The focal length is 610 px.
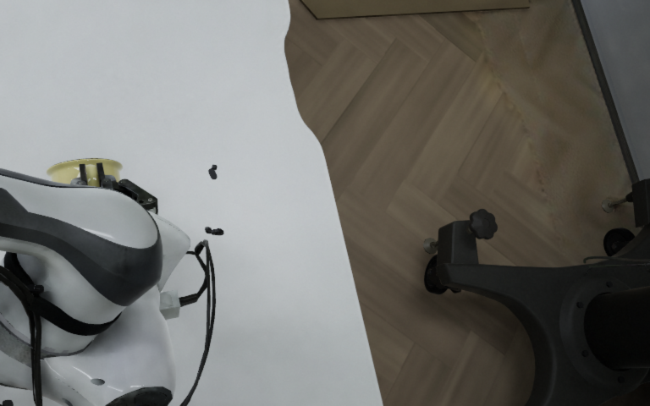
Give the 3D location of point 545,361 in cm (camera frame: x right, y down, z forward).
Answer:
(60.8, 43.8, 167.7)

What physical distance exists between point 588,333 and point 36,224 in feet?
5.24

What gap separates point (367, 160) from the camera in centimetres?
190.6

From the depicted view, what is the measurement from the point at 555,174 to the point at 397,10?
2.638ft

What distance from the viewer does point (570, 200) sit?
2.15 meters

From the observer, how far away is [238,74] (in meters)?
1.01

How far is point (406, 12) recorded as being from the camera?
2.11 meters

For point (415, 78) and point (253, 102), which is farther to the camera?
point (415, 78)

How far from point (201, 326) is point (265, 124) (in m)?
0.34

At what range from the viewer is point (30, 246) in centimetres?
41.0

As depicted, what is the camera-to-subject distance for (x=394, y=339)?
1772 millimetres

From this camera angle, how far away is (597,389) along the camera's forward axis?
166.9 cm

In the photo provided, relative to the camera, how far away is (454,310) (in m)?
1.87

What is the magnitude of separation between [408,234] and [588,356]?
0.60m

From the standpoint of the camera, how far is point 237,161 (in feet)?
3.18

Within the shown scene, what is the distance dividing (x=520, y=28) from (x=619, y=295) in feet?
3.70

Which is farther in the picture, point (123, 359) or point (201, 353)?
point (201, 353)

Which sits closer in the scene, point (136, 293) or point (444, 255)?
point (136, 293)

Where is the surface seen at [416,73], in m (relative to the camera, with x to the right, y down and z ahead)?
(0.312, -0.442, 2.067)

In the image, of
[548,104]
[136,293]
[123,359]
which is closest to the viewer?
[136,293]

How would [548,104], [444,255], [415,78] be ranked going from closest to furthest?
[444,255]
[415,78]
[548,104]

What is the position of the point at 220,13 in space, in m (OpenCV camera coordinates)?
(-0.177, -0.322, 1.031)

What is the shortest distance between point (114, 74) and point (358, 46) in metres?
1.21
